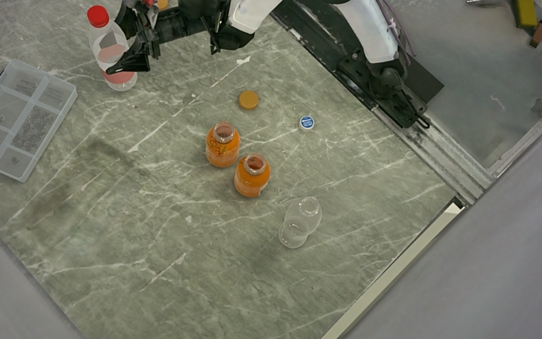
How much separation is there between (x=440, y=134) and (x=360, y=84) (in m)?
0.20

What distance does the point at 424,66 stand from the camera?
1254 millimetres

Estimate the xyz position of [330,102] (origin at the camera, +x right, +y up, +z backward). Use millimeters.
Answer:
(126, 141, -1199)

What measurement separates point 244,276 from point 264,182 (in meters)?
0.18

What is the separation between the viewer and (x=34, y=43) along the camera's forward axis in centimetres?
117.1

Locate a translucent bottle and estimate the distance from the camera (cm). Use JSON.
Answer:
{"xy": [107, 41], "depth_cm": 97.6}

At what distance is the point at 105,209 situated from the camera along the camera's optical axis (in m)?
1.07

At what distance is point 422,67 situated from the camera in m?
1.22

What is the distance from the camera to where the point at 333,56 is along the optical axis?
1234mm

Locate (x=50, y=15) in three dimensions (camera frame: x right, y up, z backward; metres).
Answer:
(-0.462, 0.322, -1.197)

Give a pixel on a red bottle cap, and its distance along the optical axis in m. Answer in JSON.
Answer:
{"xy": [93, 15], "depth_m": 0.935}

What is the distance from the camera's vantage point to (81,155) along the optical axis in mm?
1101

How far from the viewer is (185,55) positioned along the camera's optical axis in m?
1.20

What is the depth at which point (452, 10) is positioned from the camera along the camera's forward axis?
132.1 centimetres

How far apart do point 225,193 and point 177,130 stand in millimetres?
163

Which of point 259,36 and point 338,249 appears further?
point 259,36

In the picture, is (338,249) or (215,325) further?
(338,249)

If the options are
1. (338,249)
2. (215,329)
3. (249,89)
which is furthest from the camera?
(249,89)

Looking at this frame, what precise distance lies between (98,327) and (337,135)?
0.58 metres

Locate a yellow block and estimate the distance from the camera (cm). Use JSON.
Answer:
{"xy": [524, 14], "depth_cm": 131.2}
